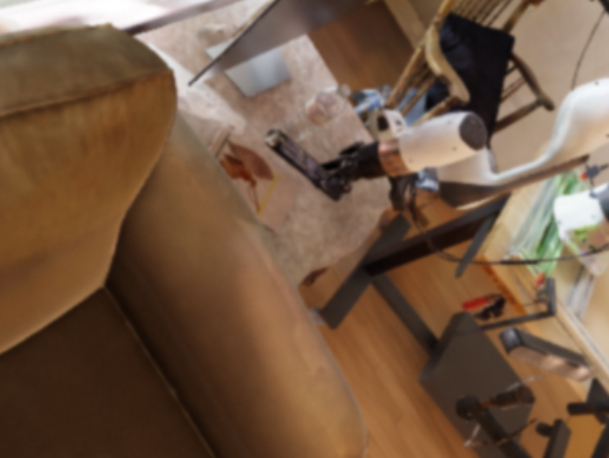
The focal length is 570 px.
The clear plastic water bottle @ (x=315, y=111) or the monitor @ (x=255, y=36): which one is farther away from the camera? clear plastic water bottle
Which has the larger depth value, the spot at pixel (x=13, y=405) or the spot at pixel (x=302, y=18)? spot at pixel (x=302, y=18)
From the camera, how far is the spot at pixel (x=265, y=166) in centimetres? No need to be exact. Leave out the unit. 130
